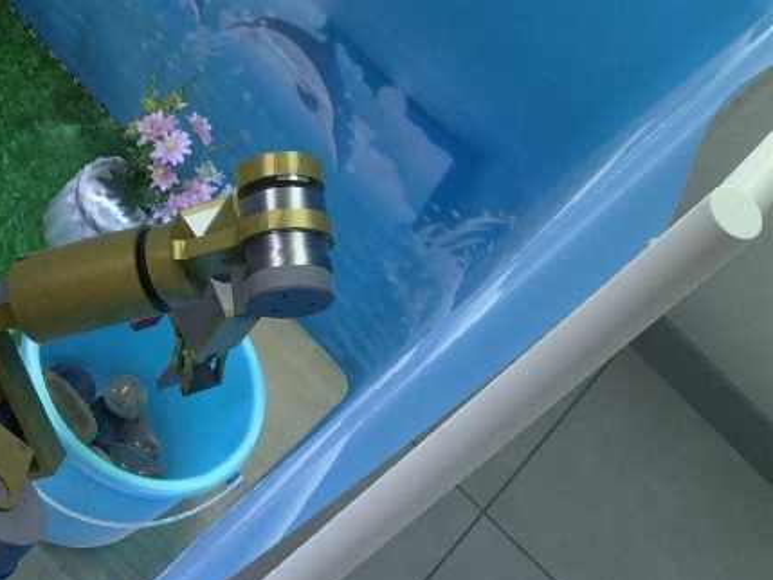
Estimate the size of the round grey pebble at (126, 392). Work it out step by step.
True span ≈ 3.7 cm
Edges: (126, 374), (126, 417)
Span in pixels = 417 - 374 = 43 px
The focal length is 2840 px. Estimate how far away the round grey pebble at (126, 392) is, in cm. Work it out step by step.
Distance from the camera = focal length * true span / span in pixels = 2840 * 3.7 / 43 = 244.4 cm
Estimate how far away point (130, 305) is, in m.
2.008
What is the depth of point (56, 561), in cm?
242.8
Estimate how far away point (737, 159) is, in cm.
360.9
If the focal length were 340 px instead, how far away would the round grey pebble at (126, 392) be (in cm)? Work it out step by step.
Distance from the camera = focal length * true span / span in pixels = 340 * 3.7 / 43 = 29.3 cm
